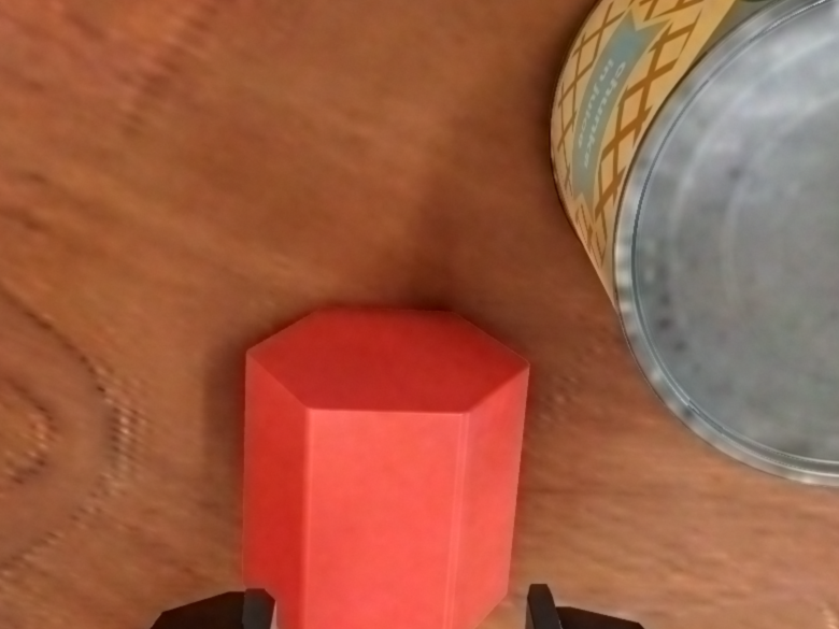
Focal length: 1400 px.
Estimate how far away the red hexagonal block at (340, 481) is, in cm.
21.0
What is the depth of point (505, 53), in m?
0.208
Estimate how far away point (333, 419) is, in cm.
18.9
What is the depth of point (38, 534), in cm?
23.8
